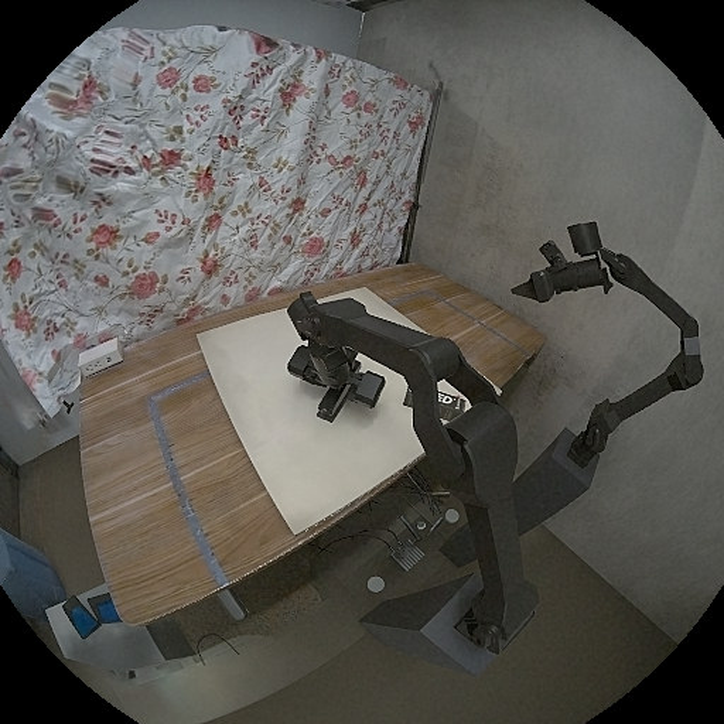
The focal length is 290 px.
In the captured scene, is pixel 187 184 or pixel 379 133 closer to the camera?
pixel 187 184

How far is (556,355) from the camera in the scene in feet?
3.304

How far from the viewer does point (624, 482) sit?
32.95 inches

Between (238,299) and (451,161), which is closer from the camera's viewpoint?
(238,299)

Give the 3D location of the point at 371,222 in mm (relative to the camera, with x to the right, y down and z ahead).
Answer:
(37, -562, 1090)

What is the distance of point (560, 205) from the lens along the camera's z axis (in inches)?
30.93

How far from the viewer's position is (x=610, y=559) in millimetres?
899

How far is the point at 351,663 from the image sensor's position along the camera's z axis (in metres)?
0.713

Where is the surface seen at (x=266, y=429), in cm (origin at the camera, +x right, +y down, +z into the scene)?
(-19.0, 13.4, 55.1)

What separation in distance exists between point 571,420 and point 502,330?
1.733ft

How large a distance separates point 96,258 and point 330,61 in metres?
0.854

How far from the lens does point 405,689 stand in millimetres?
624

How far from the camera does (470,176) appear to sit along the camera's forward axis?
3.322 feet

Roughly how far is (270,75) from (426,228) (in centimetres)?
99.1

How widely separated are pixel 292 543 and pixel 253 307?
0.732 metres

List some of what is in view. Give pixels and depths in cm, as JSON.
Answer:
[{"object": "white socket box", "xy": [105, 352], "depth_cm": 58.9}]

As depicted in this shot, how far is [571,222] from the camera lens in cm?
77.9

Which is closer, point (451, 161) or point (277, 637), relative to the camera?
point (277, 637)
